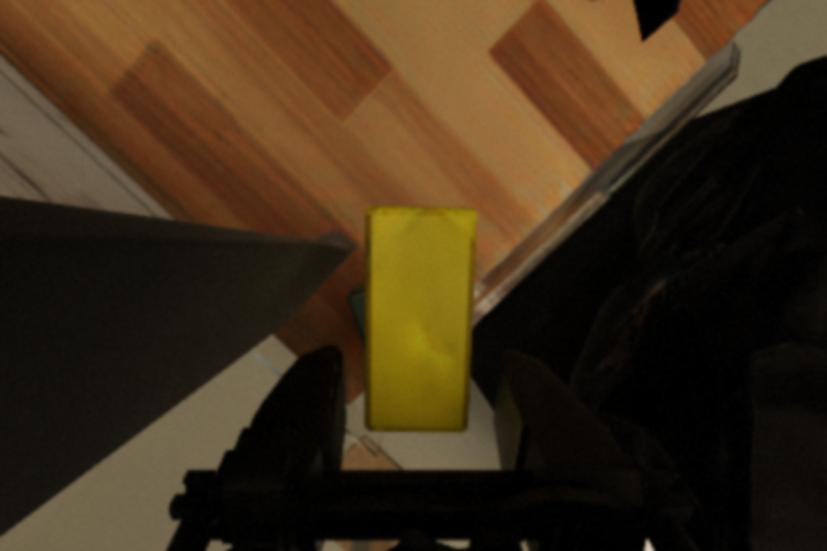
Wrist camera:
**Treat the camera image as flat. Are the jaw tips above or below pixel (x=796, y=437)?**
above

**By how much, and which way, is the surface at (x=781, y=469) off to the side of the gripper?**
right: 183 mm

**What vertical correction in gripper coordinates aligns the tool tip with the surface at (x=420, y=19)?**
up: 96 mm

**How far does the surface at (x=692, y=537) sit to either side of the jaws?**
right: 162 mm

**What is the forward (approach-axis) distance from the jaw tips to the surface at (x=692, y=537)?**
64 mm

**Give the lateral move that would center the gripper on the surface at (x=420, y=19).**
right: 3 mm

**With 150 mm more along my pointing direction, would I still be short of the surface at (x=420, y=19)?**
no

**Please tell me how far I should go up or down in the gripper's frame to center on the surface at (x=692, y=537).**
down: 154 mm

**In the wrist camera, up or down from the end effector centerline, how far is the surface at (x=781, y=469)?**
down: 94 mm

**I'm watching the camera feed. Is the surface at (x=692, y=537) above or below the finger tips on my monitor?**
below

